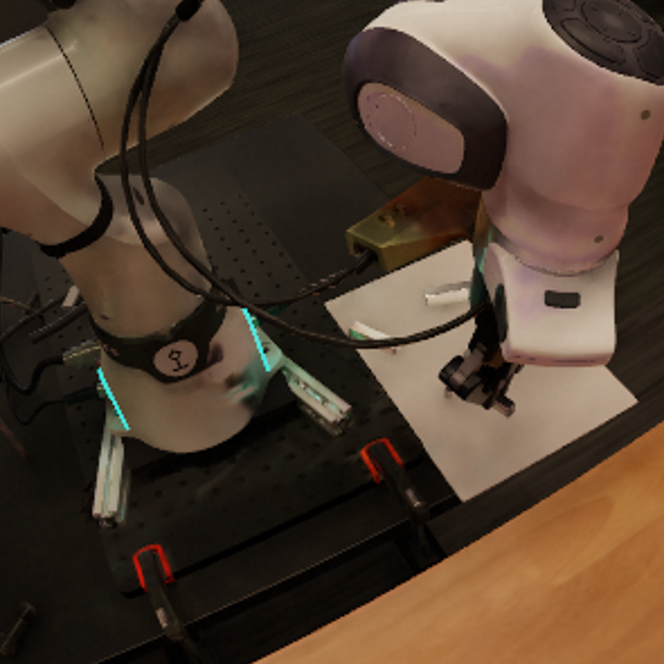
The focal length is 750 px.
Depth to the surface at (165,332), please. No need to be exact.
0.59 meters

Estimate the distance from the camera to the surface at (5,388). No need to be exact.
0.81 meters

How much distance separates the camera from the surface at (422,160)? No need to be exact.
0.39 meters

How far away from the viewer does the surface at (579,237) sit? No need to be exact.
0.39 meters

